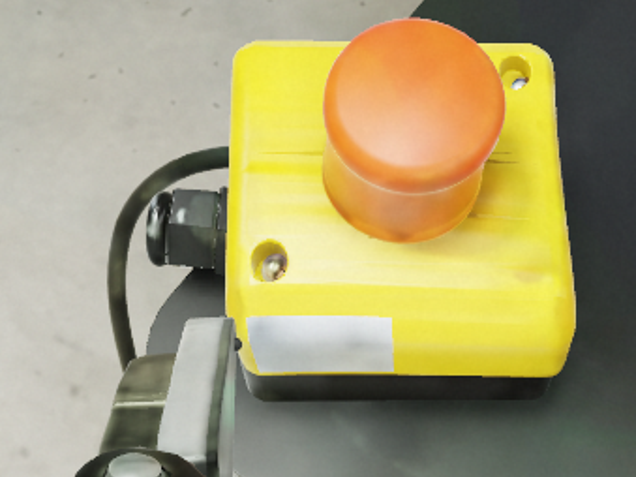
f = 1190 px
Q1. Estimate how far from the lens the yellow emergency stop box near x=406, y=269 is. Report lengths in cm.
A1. ~26.2 cm

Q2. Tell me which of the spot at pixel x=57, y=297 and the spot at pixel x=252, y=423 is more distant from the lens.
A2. the spot at pixel x=57, y=297

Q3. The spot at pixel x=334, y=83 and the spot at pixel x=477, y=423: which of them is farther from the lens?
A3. the spot at pixel x=477, y=423

